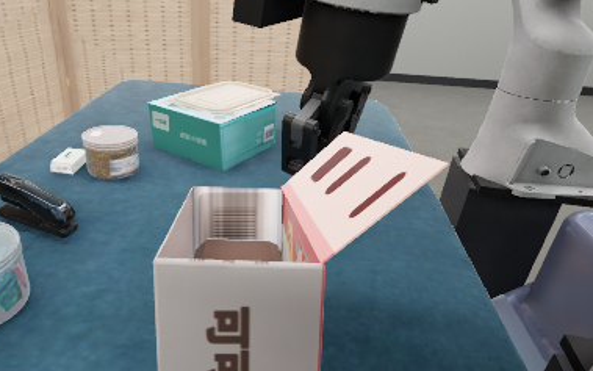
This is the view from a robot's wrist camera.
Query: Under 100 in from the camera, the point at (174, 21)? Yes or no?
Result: Yes.
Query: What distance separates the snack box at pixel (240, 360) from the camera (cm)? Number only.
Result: 11.2
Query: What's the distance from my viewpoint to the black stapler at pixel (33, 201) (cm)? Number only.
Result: 50.5
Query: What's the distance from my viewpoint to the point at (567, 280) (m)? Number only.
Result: 0.663
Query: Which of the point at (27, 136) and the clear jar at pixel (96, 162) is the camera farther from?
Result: point at (27, 136)
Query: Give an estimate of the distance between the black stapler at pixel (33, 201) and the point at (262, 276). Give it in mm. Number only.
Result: 505
